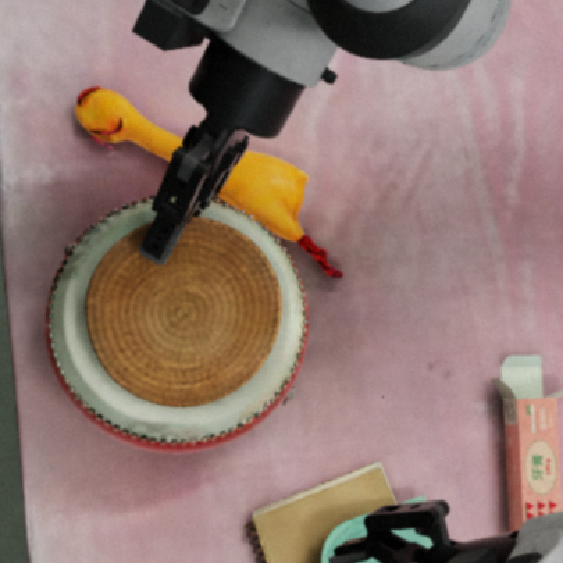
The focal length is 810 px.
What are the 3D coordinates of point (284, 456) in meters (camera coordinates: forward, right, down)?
(0.805, 0.003, 0.174)

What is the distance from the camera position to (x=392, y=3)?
0.421 metres

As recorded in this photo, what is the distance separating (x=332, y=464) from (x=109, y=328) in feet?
0.920

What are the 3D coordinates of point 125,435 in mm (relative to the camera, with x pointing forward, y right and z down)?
(690, -128, 128)

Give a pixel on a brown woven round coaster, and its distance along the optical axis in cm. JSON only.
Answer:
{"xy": [206, 339], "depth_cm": 66.8}

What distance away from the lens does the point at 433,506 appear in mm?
560

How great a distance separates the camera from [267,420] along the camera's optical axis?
0.809 m

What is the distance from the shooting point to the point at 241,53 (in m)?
0.565

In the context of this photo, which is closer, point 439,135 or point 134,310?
point 134,310

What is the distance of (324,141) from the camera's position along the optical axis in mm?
874

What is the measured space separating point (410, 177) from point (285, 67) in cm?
35.4

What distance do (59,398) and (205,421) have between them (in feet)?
0.608

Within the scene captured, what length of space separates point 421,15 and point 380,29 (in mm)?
24

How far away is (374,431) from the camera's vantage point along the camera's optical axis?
820mm

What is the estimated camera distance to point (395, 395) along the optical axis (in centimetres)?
83.0

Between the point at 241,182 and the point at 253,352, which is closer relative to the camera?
the point at 253,352

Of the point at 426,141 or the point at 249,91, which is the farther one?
the point at 426,141

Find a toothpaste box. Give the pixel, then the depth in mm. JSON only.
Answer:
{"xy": [526, 499], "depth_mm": 789}

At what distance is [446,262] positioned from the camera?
34.06 inches
